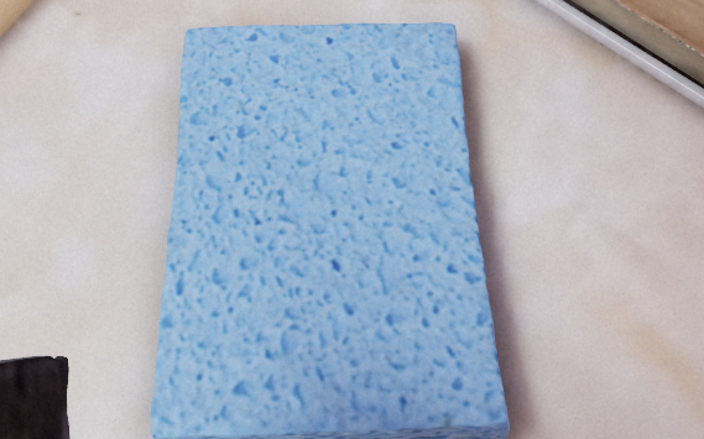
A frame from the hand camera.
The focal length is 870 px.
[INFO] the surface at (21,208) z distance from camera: 0.227 meters.
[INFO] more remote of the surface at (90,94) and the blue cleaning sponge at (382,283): The surface at (90,94).
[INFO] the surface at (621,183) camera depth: 0.228 meters.
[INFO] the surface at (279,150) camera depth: 0.217 meters.
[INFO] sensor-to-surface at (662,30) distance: 0.237 meters.
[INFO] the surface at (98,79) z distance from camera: 0.250 meters.
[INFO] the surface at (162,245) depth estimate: 0.220 meters.
